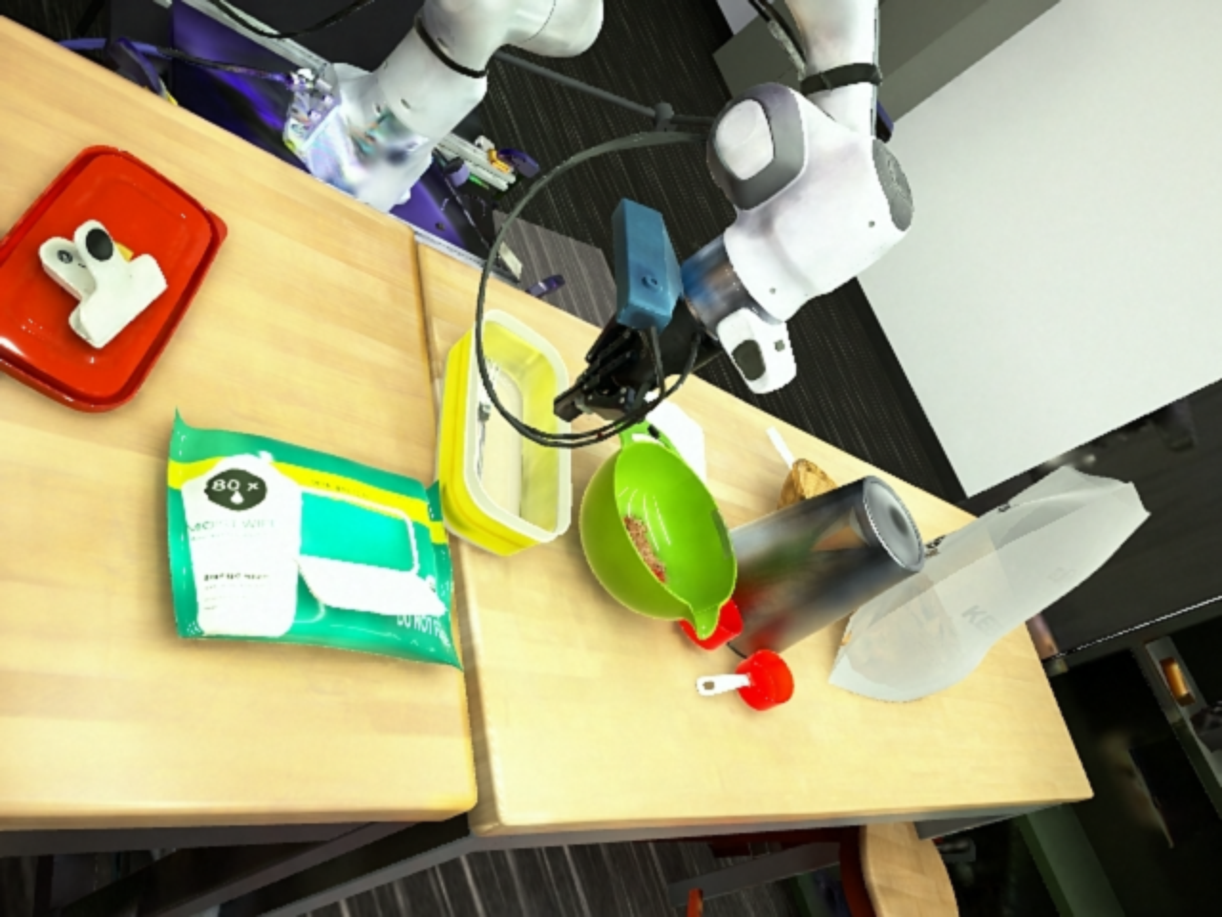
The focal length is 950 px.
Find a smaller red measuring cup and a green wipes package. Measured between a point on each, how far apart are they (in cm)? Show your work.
Smaller red measuring cup: pixel (770, 681), depth ≈ 108.3 cm
Green wipes package: pixel (235, 577), depth ≈ 61.3 cm
Difference across the image ≈ 45.9 cm
Depth difference = 108.3 - 61.3 = 47.0 cm
Total distance = sqrt(difference across the image^2 + depth difference^2) = sqrt(45.9^2 + 47.0^2) = 65.7 cm
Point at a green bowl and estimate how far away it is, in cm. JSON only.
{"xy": [690, 512], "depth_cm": 103.8}
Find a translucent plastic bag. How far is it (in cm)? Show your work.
Location: (923, 654)
Opposite edges: (848, 689), (1107, 477)
Span in the image = sqrt((1107 - 848)^2 + (689 - 477)^2) = 335 px
Actual span ≈ 41.5 cm
Distance = focal length * actual span / span in the image = 950 * 41.5 / 335 = 117.7 cm
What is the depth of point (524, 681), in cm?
81.6
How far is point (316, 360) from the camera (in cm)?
81.1
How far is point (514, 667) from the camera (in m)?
0.815
